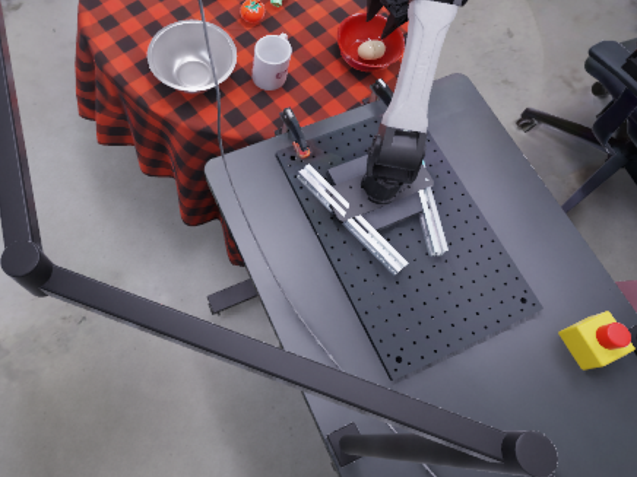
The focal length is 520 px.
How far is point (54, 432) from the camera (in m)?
1.588
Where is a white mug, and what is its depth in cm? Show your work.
Pixel: (266, 54)
Edge pixels: (268, 90), (275, 35)
Apparent span = √((275 - 268)² + (90 - 35)²) = 55 px
Real span ≈ 12.2 cm
Depth = focal length × real span / apparent span = 520 × 12.2 / 55 = 115.3 cm
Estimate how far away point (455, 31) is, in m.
2.307
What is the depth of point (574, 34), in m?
2.334
